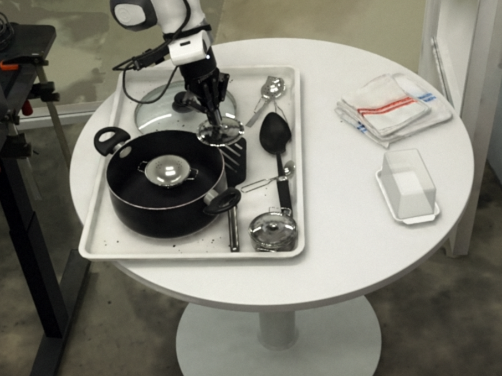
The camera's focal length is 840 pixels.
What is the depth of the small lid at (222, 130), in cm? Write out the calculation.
Actual size ≈ 9.9 cm
Opposite edges: (197, 136), (243, 126)
Size in the image = √((243 - 197)² + (136 - 126)²) = 47 px
Depth = focal length × actual size / size in the image = 840 × 9.9 / 47 = 176.9 cm
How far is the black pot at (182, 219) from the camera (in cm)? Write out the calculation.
Actual size ≈ 25.3 cm
Opposite edges: (109, 192), (223, 158)
Size in the image = √((223 - 109)² + (192 - 158)²) = 119 px
Depth = focal length × actual size / size in the image = 840 × 25.3 / 119 = 178.6 cm
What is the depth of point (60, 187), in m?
2.917
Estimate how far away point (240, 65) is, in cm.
209.9
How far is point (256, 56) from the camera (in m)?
2.176
